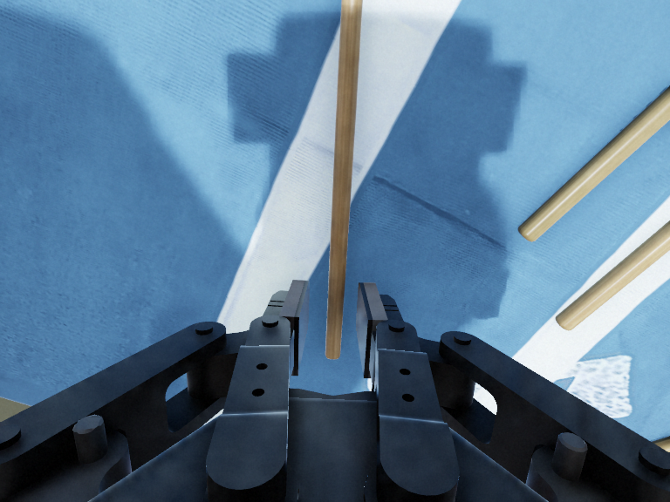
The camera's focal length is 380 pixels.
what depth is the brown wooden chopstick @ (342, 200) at Around 13.8 cm
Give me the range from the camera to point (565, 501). Around 6.9 cm
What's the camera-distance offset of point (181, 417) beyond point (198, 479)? Around 3.9 cm
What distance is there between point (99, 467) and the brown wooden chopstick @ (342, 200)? Around 10.1 cm
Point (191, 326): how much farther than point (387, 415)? Around 4.0 cm
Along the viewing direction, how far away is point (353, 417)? Around 7.8 cm
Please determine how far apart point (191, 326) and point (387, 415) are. Around 6.6 cm
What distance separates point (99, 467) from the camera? Around 7.2 cm
